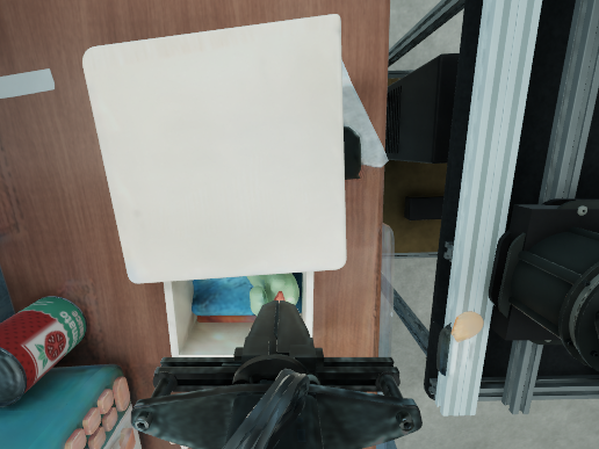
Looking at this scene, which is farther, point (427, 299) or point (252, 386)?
point (427, 299)

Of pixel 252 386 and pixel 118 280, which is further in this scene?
pixel 118 280

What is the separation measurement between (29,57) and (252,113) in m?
0.234

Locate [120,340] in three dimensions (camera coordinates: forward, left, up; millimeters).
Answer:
(318, 199, -128)

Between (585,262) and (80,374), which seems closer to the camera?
(585,262)

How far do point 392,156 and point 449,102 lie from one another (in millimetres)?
195

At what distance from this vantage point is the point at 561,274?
246mm

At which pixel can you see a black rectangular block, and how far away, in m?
(427, 202), 0.778 m

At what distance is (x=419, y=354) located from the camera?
1.127 meters

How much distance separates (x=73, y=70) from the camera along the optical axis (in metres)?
0.252

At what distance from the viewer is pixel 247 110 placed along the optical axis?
17.5cm

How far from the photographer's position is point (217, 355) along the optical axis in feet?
0.765

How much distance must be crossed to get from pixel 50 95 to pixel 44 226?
0.411ft

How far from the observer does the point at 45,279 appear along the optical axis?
0.296 metres

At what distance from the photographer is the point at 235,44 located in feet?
0.545

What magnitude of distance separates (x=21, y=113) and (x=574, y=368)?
678 mm

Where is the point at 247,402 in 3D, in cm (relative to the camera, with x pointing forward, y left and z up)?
(9.8, 1.7, -5.9)

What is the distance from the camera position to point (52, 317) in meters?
0.276
